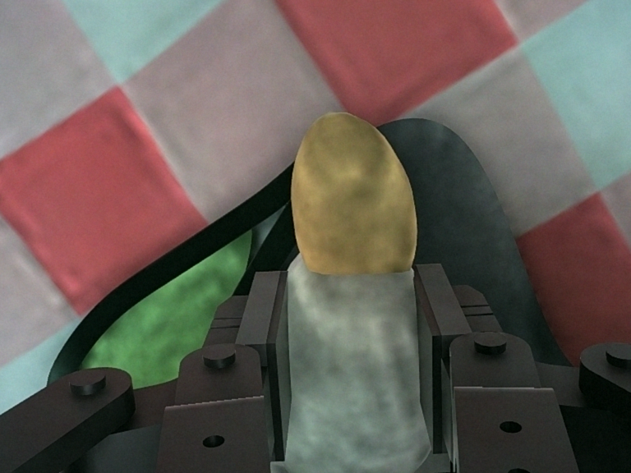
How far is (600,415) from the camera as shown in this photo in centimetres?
10.6

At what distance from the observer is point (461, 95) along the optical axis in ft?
0.572

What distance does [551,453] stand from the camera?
0.260 ft

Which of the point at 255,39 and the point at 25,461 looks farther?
the point at 255,39

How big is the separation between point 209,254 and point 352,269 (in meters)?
0.045

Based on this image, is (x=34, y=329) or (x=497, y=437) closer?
(x=497, y=437)

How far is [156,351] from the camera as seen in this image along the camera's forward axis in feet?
0.608

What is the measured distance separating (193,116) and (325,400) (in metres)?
0.073

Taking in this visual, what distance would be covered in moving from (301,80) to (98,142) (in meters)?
0.049

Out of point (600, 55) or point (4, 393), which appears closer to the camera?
point (600, 55)

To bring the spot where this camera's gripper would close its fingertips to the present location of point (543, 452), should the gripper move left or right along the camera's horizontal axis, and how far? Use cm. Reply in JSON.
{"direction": "right", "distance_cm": 1.7}

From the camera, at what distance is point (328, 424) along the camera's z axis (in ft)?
0.479

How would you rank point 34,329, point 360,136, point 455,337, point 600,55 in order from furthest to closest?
point 34,329 > point 600,55 > point 360,136 > point 455,337

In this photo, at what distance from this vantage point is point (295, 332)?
0.481ft

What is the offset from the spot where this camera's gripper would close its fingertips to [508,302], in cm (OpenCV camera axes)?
(3.9, -0.2, 2.6)

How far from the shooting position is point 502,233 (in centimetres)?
17.8

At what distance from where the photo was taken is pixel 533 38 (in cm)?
17.0

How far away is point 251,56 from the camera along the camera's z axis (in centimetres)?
17.2

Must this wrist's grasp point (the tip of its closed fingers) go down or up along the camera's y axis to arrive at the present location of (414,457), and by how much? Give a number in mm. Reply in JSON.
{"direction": "down", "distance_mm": 26}

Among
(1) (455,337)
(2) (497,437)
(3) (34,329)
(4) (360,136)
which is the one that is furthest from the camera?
(3) (34,329)

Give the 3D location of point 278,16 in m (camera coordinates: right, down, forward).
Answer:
(-0.008, -0.049, 0.170)

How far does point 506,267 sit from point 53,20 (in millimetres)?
117

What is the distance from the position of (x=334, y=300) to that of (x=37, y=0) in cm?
9.4

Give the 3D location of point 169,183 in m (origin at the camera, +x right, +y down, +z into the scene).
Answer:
(-0.034, -0.013, 0.181)

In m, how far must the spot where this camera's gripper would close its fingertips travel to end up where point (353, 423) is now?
0.020

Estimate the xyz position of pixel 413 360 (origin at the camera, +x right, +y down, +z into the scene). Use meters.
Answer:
(0.018, 0.023, 0.143)

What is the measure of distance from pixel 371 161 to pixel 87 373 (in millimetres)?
62
